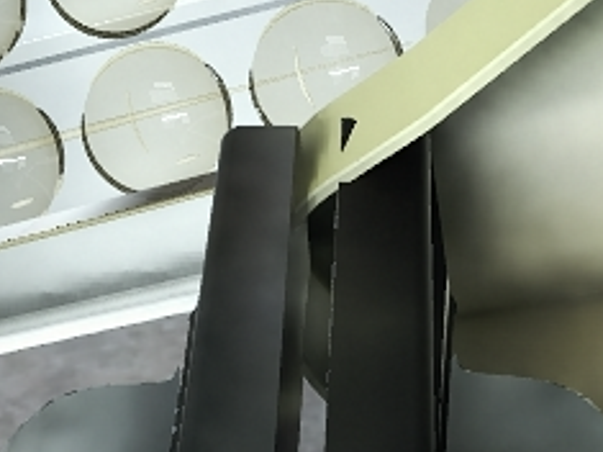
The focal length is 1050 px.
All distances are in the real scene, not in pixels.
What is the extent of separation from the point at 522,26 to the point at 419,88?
1.1 cm

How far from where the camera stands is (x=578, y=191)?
0.098 m

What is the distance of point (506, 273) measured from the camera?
10.4cm

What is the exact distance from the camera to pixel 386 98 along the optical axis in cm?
8.7

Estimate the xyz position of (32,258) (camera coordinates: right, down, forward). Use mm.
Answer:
(-82, 9, 330)

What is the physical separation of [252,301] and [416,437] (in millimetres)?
16

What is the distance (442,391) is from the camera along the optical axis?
2.77 inches

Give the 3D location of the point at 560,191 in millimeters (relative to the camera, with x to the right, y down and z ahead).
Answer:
(25, -3, 98)

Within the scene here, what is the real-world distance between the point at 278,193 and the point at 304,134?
14mm

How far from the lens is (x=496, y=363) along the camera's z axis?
0.101 meters

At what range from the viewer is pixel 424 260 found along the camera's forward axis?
7.6 cm

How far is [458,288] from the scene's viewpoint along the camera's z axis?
0.105 meters

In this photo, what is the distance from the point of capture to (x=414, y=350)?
0.230ft

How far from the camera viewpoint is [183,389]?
73 mm

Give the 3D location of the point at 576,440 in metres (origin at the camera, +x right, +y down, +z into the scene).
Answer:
(0.018, 0.014, 0.068)
